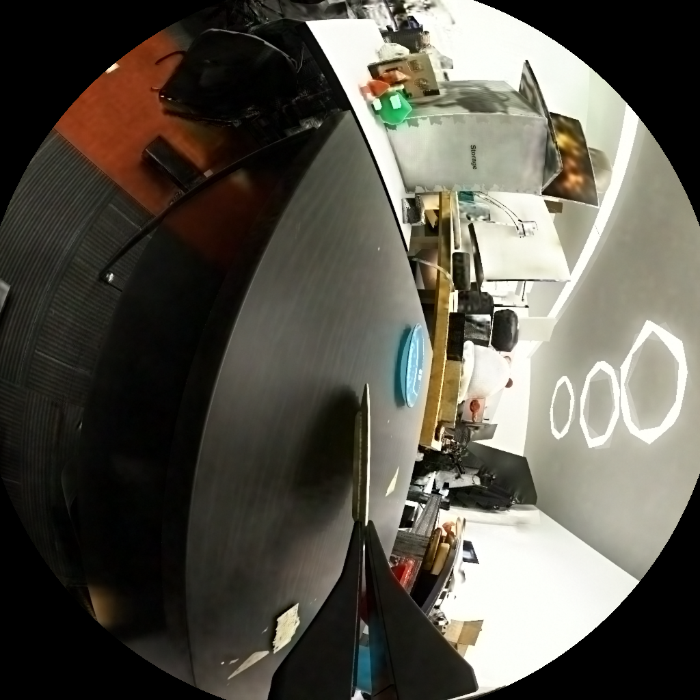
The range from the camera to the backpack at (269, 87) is 46.4 cm.
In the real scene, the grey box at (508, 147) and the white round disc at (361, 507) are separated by 77.4 cm, point to point.
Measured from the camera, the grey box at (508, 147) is 41.5 cm away.
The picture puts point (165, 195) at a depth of 56.3 cm.
